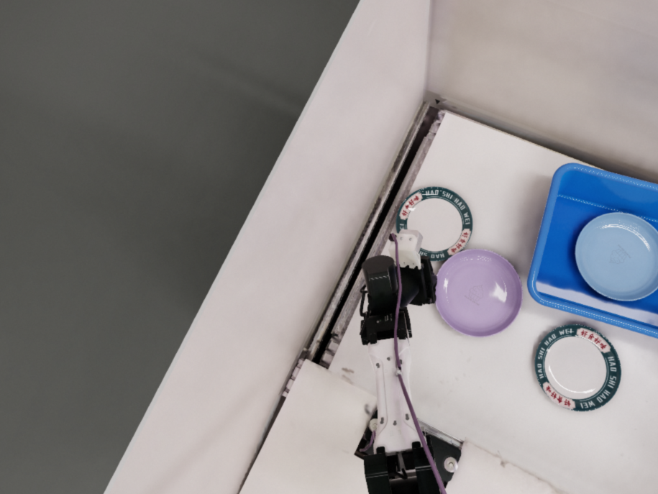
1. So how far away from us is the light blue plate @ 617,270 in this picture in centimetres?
Approximately 95.3 cm
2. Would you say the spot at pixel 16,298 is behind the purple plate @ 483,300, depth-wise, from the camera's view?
Yep
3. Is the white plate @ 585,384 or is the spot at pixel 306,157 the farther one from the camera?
The white plate @ 585,384
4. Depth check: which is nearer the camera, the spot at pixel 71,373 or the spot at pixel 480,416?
The spot at pixel 480,416
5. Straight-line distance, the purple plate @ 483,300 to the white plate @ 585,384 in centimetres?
Approximately 27.8 cm
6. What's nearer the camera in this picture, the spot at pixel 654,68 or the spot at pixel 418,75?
The spot at pixel 654,68
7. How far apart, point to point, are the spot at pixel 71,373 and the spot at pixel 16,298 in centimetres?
Approximately 42.8 cm
